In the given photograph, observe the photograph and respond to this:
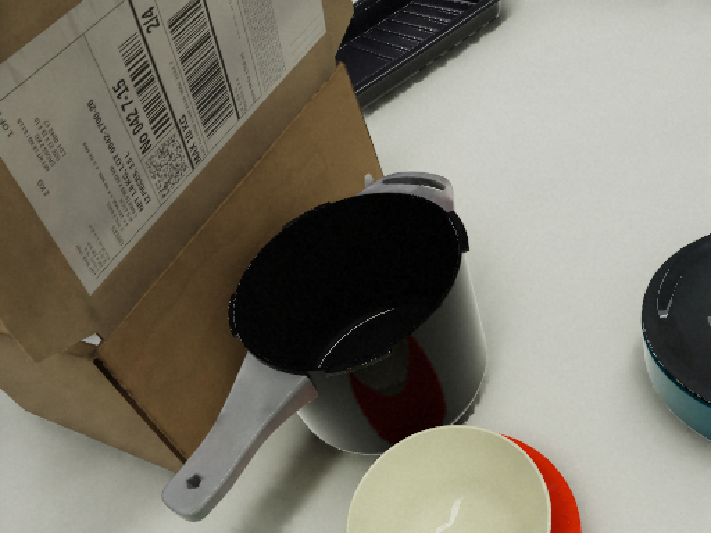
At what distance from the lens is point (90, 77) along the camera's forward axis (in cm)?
26.5

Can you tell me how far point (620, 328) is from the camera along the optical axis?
36.9 cm

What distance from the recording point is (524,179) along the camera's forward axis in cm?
48.1

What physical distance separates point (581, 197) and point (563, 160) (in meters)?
0.043

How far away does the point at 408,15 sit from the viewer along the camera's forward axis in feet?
2.368

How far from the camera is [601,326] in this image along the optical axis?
0.374 metres

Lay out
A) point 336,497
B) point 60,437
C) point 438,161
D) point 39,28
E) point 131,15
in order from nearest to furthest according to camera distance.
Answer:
1. point 39,28
2. point 131,15
3. point 336,497
4. point 60,437
5. point 438,161

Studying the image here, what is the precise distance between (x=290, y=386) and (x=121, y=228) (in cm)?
9.8

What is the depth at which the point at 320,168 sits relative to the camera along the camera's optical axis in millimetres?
431

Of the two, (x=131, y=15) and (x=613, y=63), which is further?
(x=613, y=63)

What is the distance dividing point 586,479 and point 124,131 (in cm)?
24.6

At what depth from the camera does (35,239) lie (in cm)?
26.5

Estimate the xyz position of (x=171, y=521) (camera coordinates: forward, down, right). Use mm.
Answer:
(373, 132, -95)

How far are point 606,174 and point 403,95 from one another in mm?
215

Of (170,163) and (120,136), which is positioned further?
(170,163)

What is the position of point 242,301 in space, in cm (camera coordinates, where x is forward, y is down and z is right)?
(35.8, 1.8, -5.6)

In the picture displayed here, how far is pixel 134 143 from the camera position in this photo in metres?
0.296
